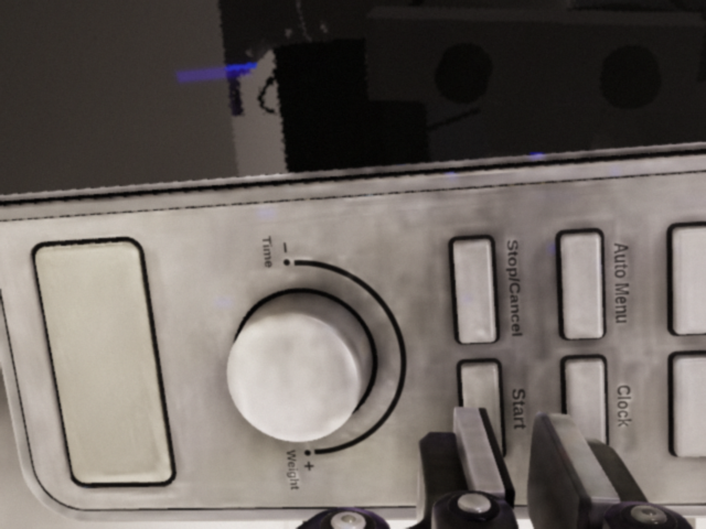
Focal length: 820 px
Up or down in the image to point at the surface at (288, 341)?
=> up
The gripper tips — how far from the surface at (167, 506)?
=> about 8.4 cm
What's the depth of the surface at (253, 478) in this frame?
=> about 19.1 cm
How far away does the surface at (288, 341) sit from the point where this was shot?
=> about 16.7 cm
Work out how far left or right the surface at (253, 478) is from the claw.
=> left 5.5 cm
